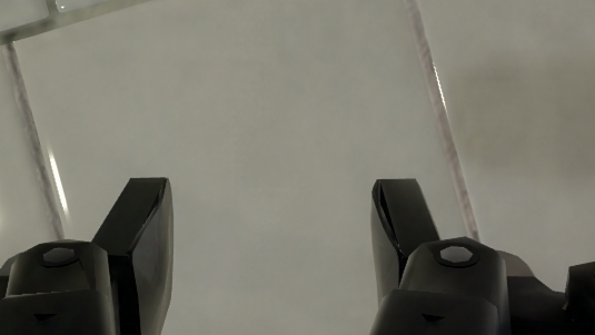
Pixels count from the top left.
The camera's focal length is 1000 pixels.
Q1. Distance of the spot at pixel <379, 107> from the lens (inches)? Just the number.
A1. 10.6

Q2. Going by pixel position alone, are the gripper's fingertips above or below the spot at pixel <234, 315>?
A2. above

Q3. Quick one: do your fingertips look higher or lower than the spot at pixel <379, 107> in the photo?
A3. lower

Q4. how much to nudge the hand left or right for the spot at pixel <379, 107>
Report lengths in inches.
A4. right 1.0

